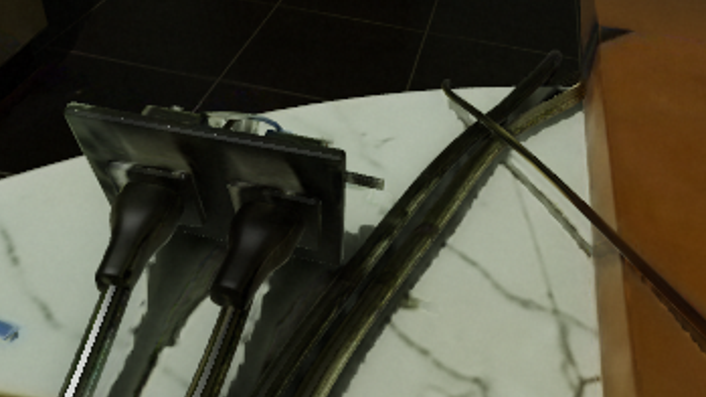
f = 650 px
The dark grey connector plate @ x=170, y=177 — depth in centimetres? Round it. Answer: 25 cm
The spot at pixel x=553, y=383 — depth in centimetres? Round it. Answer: 24 cm
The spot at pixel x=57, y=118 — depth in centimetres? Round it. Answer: 160 cm
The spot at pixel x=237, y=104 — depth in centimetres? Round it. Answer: 169 cm
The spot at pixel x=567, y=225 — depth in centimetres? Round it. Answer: 30 cm
